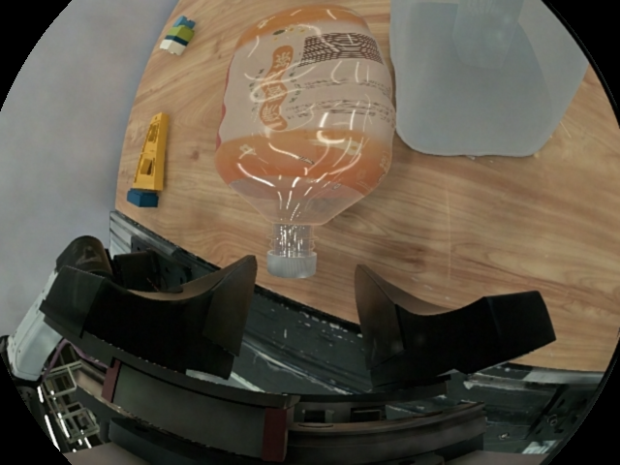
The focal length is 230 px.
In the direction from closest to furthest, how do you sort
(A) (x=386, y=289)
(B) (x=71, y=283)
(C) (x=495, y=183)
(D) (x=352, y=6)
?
(B) (x=71, y=283) → (A) (x=386, y=289) → (C) (x=495, y=183) → (D) (x=352, y=6)

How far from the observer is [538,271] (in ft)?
0.335

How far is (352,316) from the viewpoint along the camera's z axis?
16.7 cm

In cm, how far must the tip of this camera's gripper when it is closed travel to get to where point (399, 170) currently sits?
8.7

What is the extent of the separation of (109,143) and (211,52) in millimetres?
379

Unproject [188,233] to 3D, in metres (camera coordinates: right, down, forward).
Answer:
(-0.148, 0.002, 0.252)

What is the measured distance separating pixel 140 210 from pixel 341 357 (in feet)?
1.247

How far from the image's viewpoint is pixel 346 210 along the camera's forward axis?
16.5cm

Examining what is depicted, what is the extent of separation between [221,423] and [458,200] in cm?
16.1

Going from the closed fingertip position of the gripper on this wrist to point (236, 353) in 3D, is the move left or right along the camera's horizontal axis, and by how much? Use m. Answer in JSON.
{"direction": "left", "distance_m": 0.037}

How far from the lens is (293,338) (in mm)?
191

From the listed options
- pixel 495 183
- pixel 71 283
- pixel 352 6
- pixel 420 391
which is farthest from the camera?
pixel 352 6

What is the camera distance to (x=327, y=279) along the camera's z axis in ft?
0.573

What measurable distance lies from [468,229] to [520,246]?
0.144 feet

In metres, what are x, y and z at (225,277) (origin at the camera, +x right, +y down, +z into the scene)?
(-0.039, 0.021, 0.099)

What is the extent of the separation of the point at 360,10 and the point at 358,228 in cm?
21.1

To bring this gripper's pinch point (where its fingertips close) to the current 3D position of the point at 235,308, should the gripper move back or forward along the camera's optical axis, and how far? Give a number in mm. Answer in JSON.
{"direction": "back", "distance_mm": 32}

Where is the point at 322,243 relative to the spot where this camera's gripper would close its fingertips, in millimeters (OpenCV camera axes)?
(12, -6, 34)

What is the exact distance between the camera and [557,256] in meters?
0.094

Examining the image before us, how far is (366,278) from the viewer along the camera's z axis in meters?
0.119

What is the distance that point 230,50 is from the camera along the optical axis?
0.705 feet

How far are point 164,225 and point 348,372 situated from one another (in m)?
0.295

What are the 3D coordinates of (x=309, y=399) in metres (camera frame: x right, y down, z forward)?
(0.000, 0.054, 0.061)

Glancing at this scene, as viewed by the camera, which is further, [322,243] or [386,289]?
[322,243]

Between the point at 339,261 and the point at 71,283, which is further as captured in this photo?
the point at 339,261

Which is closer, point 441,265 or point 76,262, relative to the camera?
point 441,265

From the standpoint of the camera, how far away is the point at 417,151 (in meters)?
0.139
